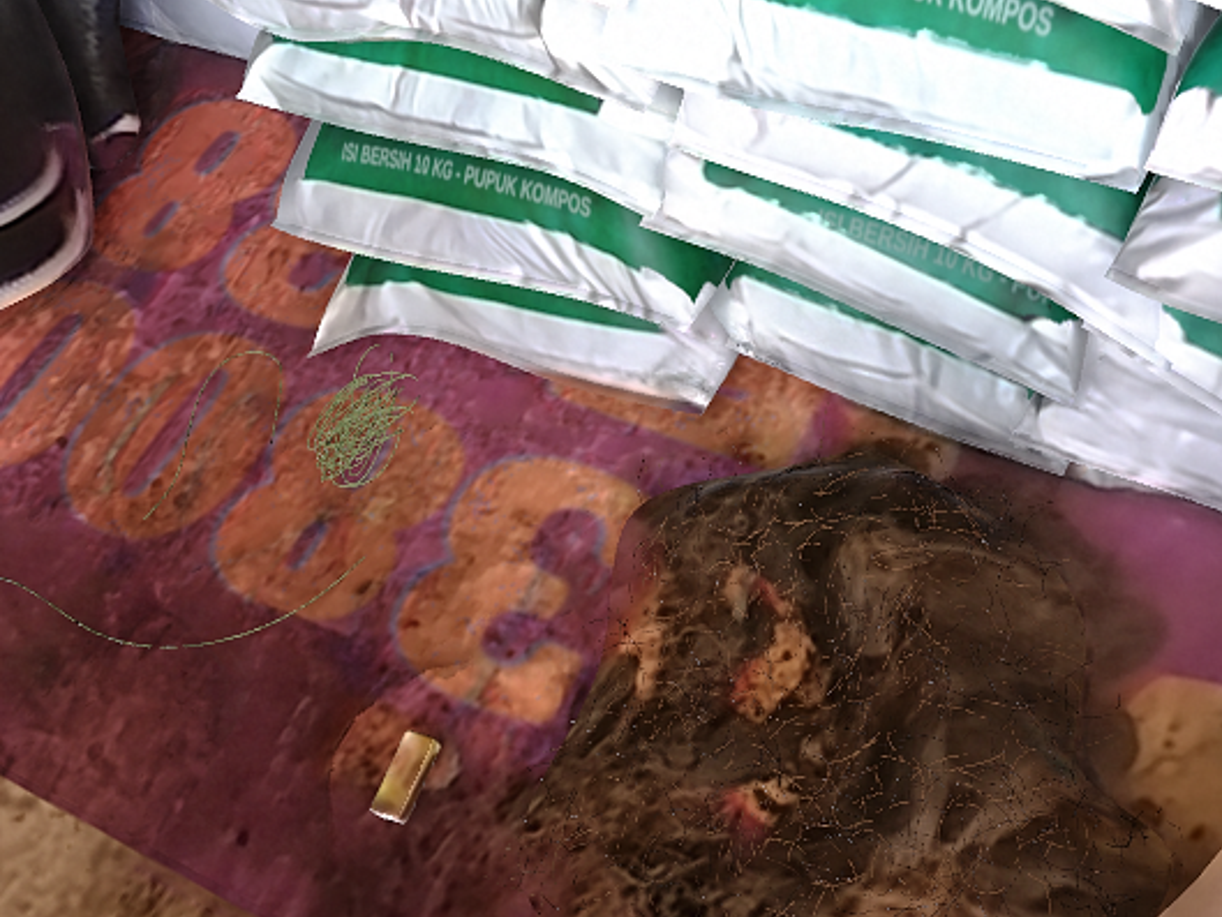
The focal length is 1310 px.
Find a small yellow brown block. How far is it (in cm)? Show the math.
Pixel: (393, 786)
Edges: (387, 817), (425, 734)
Apparent size = sqrt((425 - 387)^2 + (817 - 734)^2) = 91 px
Physical size: about 5.4 cm
Depth = focal length * physical size / apparent size = 1310 * 5.4 / 91 = 77.7 cm
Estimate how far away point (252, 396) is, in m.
1.00
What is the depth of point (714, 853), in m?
0.75
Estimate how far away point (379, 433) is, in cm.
95.8
